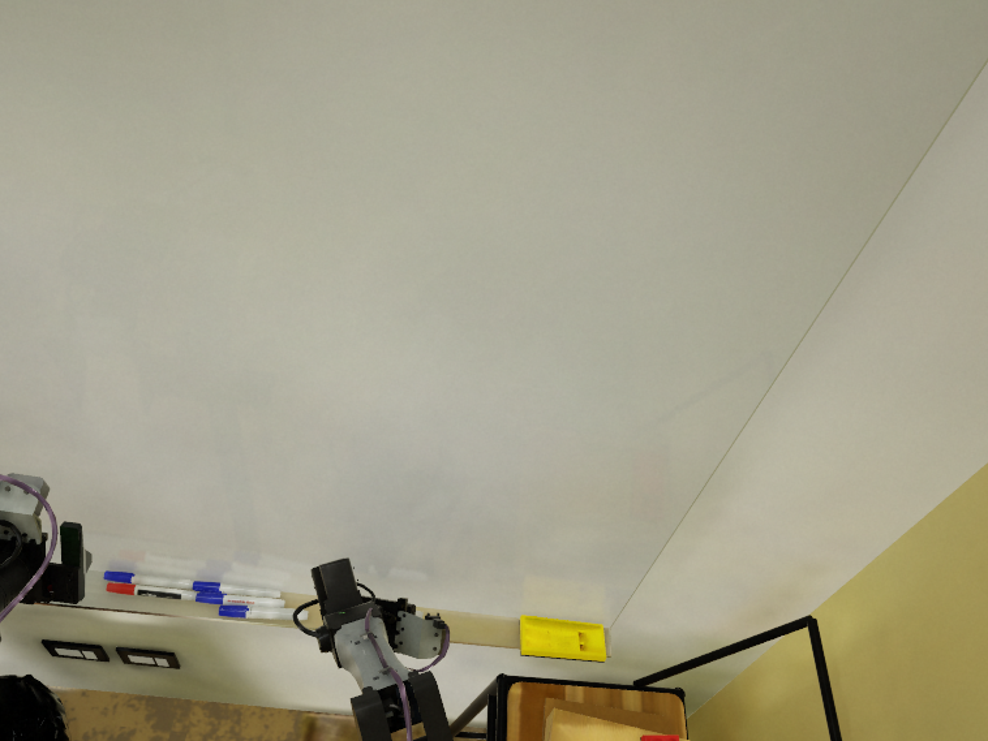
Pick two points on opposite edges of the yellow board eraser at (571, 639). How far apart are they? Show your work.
True size ≈ 14.3 cm
Edges: (520, 635), (604, 642)
Size in the image = √((604 - 520)² + (642 - 635)²) = 84 px
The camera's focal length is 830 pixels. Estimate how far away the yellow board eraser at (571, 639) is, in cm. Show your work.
Distance from the camera = focal length × true size / size in the image = 830 × 14.3 / 84 = 141.3 cm
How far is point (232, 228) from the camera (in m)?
0.741
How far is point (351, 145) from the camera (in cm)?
66.3
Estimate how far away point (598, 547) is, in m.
1.195
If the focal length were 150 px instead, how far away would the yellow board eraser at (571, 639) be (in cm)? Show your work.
Distance from the camera = focal length × true size / size in the image = 150 × 14.3 / 84 = 25.5 cm
